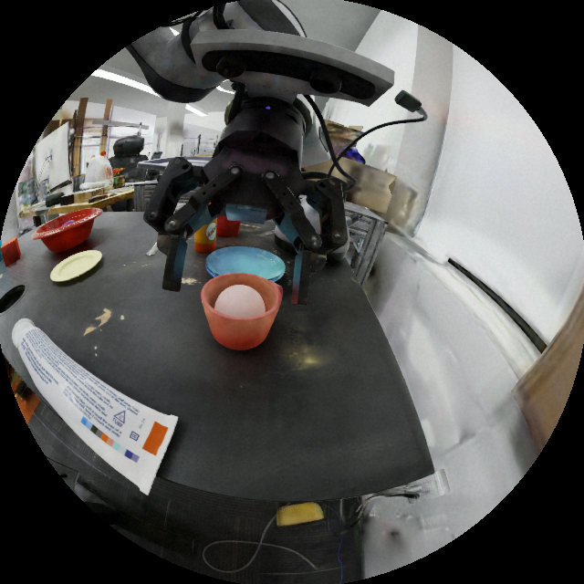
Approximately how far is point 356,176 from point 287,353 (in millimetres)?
719

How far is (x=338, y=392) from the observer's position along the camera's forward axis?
134 mm

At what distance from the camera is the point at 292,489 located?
7.3 centimetres

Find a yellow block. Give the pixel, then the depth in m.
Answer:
(301, 510), 0.398 m

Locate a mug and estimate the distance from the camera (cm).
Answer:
(245, 334), 13.1 cm

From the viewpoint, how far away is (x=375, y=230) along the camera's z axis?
499 mm

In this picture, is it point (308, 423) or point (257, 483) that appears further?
point (308, 423)

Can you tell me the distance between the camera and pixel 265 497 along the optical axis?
6.7 cm

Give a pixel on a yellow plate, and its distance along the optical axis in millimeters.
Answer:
(65, 267), 169 millimeters

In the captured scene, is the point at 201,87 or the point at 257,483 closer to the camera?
the point at 257,483

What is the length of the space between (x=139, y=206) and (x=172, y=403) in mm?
643

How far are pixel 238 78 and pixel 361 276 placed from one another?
1.837 feet

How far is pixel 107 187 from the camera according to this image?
1.920 ft

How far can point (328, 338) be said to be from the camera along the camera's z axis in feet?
0.60

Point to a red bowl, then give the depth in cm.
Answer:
(68, 241), 20.1 cm

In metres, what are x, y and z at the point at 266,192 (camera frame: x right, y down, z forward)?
(-0.018, -0.071, 0.134)

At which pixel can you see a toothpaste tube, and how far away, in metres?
(112,417), 0.066 metres

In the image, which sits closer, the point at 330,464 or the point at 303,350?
the point at 330,464

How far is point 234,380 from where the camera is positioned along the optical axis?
12.8 centimetres

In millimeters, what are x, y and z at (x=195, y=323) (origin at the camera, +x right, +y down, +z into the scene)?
(-84, 28, 164)

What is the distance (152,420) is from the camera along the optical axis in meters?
0.08
